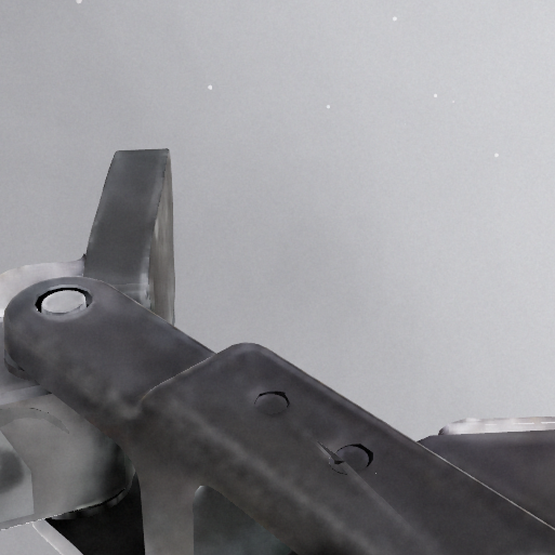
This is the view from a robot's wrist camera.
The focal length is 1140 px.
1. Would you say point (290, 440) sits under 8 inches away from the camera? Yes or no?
Yes.
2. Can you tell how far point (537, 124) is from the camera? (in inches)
Around 12.7 inches.
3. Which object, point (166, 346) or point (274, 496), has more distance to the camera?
Point (166, 346).
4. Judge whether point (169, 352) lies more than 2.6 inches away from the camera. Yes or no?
Yes.
